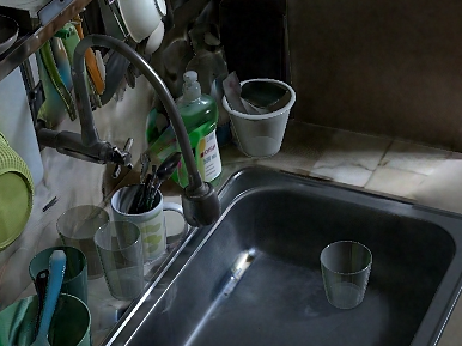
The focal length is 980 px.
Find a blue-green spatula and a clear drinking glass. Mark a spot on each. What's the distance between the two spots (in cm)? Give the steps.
Blue-green spatula: pixel (58, 260), depth ≈ 140.1 cm
Clear drinking glass: pixel (108, 240), depth ≈ 148.2 cm
Offset in the image plane ≈ 7.7 cm
Depth offset = 148.2 − 140.1 = 8.1 cm
Distance = √(offset in the image plane² + depth offset²) = √(7.7² + 8.1²) = 11.2 cm
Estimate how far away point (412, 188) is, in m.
1.615
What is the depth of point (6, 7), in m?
1.061
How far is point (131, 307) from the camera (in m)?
1.483
